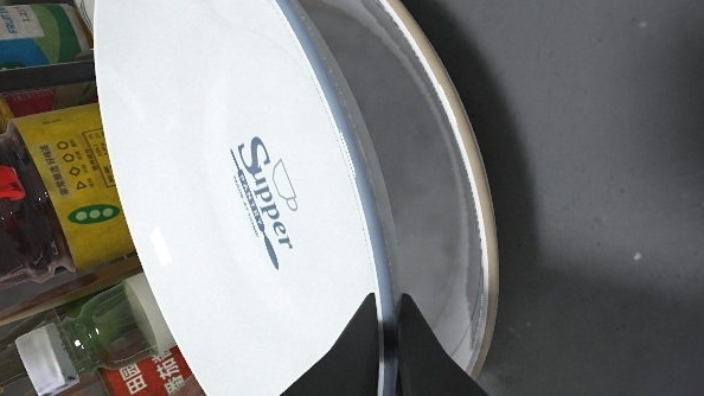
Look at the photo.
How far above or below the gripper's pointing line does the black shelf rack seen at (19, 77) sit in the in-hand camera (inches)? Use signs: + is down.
-0.9
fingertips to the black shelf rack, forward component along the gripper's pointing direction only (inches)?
6.6
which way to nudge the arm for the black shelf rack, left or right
left
